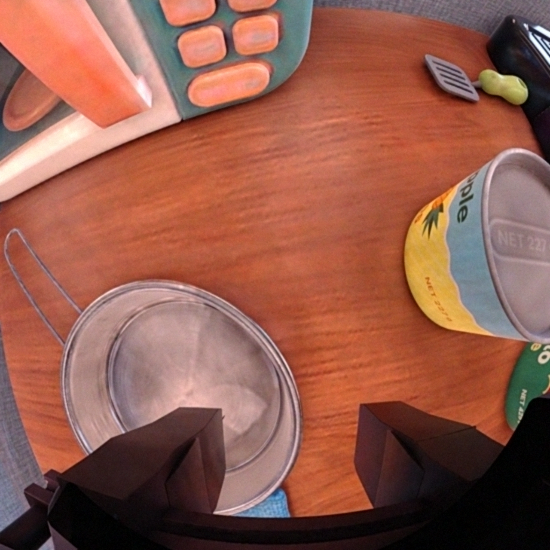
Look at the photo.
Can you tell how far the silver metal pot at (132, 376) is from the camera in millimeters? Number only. 109
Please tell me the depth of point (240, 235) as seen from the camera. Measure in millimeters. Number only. 115
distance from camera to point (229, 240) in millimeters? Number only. 115
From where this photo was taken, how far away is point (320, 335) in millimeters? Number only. 111
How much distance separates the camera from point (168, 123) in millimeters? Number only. 116
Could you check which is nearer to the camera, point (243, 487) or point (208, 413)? point (208, 413)
